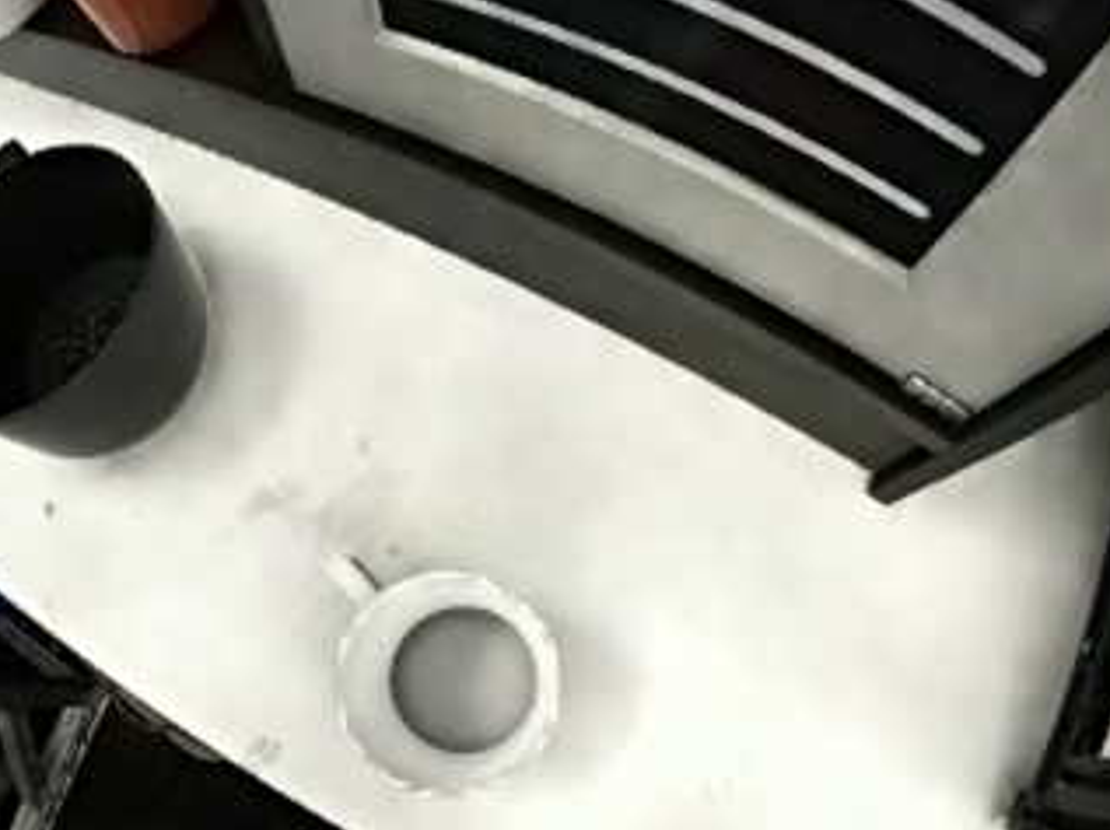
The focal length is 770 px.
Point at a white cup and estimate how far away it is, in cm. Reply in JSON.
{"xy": [449, 719], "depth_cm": 30.0}
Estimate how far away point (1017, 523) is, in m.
0.312
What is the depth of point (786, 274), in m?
0.231
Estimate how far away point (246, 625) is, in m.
0.316
